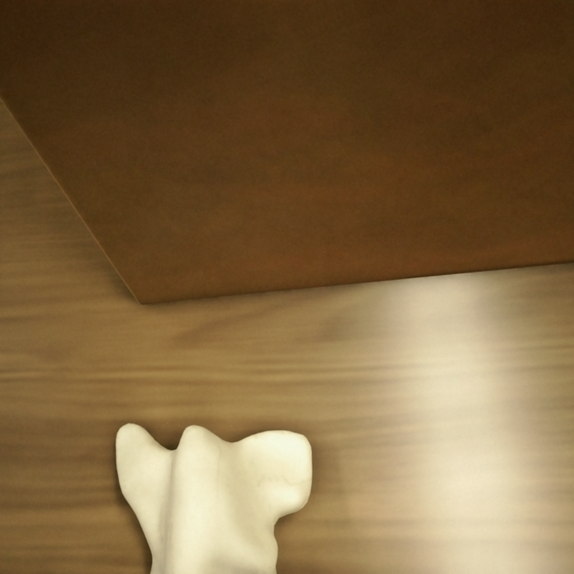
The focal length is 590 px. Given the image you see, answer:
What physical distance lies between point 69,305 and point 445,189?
8.24 inches

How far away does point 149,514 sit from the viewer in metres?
0.266

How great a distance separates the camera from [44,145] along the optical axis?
0.633 ft

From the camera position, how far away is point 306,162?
0.721ft

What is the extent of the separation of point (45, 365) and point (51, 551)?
9.2 cm

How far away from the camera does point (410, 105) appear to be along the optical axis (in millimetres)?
195

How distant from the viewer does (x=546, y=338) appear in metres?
0.323

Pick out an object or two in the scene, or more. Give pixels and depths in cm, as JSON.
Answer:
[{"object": "white cloth", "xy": [205, 524], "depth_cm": 22.9}]

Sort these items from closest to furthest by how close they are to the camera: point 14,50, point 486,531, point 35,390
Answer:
1. point 14,50
2. point 486,531
3. point 35,390

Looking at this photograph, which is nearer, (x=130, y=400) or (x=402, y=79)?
(x=402, y=79)

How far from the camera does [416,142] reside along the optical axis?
0.215 metres

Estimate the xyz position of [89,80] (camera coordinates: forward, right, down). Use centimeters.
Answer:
(16.8, -5.6, -5.8)

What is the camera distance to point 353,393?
0.311 metres

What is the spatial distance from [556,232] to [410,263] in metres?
0.074

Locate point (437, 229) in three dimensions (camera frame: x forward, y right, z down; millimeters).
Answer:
(283, 72, -27)

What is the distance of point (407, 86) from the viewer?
0.186 metres

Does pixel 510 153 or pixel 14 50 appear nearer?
pixel 14 50

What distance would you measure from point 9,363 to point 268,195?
0.178 metres
